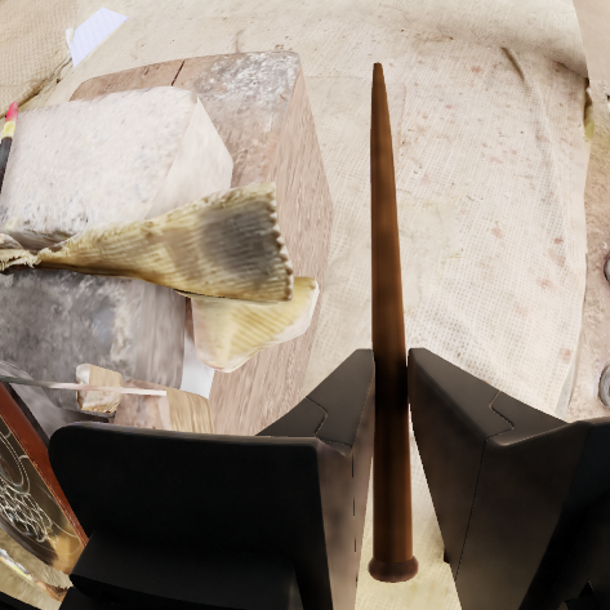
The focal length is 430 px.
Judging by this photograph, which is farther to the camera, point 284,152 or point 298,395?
point 298,395

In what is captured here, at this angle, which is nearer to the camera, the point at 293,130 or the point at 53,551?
the point at 53,551

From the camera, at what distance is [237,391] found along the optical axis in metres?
0.289

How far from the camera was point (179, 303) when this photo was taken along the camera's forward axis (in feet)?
0.828

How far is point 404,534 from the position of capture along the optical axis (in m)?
0.091

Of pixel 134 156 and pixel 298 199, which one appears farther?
pixel 298 199

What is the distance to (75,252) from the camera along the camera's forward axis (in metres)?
0.196

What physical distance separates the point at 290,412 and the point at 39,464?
0.153 meters

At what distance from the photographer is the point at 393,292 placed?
10.7 cm

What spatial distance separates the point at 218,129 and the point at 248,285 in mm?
153

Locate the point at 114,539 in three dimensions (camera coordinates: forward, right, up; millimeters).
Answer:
(40, -22, -26)

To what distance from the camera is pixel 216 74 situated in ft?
1.044

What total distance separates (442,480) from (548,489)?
0.039m

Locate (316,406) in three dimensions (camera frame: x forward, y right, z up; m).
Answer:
(0.069, 0.002, -0.017)

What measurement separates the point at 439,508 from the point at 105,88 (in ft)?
1.426

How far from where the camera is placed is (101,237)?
19.2 centimetres

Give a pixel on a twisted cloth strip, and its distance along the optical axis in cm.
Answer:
[185,237], 19.8 cm

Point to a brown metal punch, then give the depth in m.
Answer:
(390,552), 0.090 m

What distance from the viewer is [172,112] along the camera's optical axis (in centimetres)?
21.5
